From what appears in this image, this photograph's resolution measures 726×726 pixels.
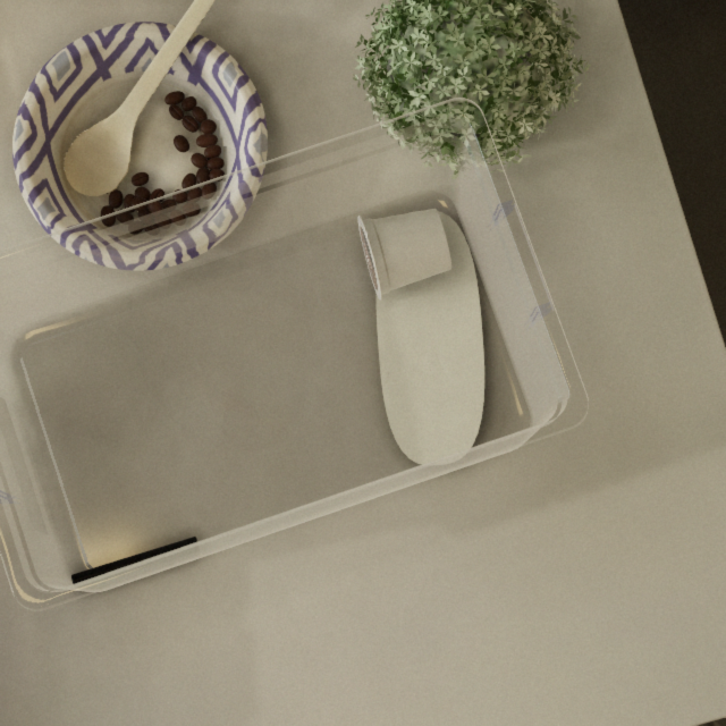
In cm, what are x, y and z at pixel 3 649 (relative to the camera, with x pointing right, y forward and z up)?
(-20.8, 146.8, -16.6)

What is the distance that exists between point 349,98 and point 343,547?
272mm

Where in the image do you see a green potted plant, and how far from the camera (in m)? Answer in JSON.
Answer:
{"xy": [459, 35], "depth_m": 1.422}

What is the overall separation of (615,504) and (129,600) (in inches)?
11.33

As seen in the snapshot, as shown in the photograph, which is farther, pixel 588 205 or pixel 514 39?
pixel 588 205

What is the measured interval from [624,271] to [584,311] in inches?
1.33

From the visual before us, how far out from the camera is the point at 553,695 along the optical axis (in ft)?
4.775

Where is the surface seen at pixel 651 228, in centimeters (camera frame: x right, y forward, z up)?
(17.2, 150.9, 8.0)

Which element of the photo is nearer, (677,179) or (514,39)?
(514,39)

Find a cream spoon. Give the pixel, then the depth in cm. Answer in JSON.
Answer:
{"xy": [90, 158], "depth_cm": 152.0}

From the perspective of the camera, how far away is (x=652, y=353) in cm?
149.4

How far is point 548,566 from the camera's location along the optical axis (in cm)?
147.0

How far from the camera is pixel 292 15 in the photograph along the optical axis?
1541 millimetres

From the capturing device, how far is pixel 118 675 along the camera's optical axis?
57.60 inches

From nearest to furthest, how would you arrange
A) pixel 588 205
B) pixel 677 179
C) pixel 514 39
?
pixel 514 39 < pixel 588 205 < pixel 677 179

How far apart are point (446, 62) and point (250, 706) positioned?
0.384 meters

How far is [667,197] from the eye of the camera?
1.513 meters

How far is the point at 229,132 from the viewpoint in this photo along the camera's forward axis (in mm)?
1516

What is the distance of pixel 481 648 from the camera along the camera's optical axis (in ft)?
4.795
